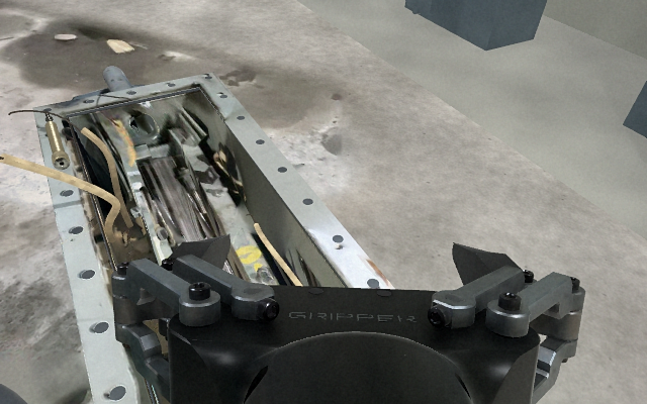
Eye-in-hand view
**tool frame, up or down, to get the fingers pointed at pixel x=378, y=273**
down

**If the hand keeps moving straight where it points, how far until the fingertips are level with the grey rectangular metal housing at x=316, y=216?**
402mm

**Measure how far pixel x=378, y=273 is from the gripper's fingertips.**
356mm

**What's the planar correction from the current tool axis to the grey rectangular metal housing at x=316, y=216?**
left: 21mm, then down: 95mm

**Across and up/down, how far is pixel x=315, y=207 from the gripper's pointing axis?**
left: 22mm, then down: 86mm

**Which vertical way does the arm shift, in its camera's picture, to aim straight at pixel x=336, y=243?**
down

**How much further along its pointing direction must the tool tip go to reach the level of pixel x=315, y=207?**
418mm

